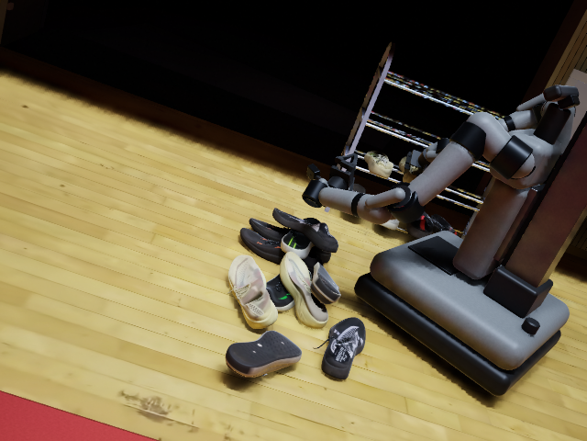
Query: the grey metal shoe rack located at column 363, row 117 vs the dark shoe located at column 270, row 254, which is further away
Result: the grey metal shoe rack
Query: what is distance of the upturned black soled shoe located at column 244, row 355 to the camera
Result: 4.7 feet
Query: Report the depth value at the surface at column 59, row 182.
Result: 6.5 feet
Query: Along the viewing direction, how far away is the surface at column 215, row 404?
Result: 4.5 feet
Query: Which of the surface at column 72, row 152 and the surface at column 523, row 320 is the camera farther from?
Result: the surface at column 72, row 152
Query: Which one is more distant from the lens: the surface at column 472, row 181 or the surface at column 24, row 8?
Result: the surface at column 472, row 181
